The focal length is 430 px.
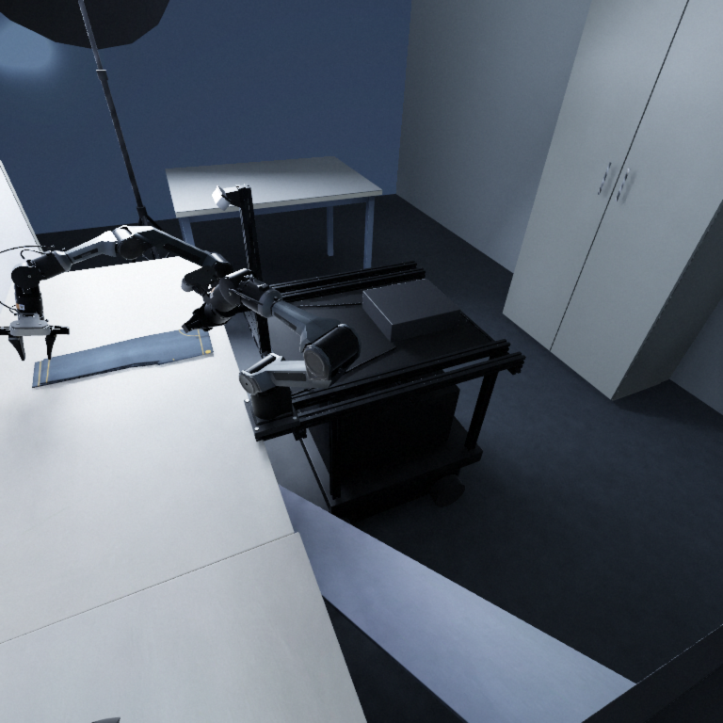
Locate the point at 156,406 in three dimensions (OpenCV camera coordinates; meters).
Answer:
(-0.539, 0.118, 1.124)

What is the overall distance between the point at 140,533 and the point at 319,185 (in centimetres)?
225.5

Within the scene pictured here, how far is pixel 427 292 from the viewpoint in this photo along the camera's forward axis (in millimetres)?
1500

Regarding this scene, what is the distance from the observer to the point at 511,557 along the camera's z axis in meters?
1.61

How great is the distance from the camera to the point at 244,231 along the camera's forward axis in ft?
3.53

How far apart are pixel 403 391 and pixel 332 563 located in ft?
1.52

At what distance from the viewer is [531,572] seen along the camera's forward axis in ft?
5.14

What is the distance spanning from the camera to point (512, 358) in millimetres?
1306

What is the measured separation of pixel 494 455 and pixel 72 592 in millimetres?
1669

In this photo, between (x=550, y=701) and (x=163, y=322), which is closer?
(x=550, y=701)

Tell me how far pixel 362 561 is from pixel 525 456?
4.225 ft

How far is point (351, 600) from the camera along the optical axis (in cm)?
88.6

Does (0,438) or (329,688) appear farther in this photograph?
(0,438)

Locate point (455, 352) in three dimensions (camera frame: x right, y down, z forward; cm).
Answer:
(28.7, -2.7, 131.0)

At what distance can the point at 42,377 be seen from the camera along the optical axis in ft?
3.87

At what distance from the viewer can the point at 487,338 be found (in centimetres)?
143.4

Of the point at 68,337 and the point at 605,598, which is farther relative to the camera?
the point at 605,598
